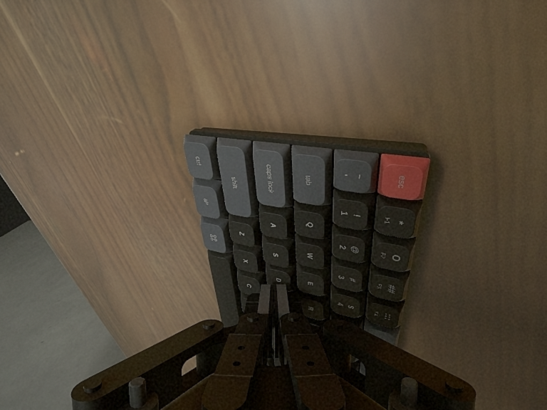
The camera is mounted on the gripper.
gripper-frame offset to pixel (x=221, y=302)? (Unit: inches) 1.3 left / 0.6 down / 1.5 forward
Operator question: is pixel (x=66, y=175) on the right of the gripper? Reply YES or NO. NO
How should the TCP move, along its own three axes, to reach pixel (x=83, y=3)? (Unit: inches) 3.7 left / 6.1 up / 0.5 forward
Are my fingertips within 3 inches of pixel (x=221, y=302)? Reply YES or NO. YES
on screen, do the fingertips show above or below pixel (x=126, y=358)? above
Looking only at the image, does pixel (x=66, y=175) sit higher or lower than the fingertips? higher
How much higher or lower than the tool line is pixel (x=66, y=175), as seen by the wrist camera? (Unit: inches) 2.5 up
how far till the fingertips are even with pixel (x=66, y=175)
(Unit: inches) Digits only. 2.9
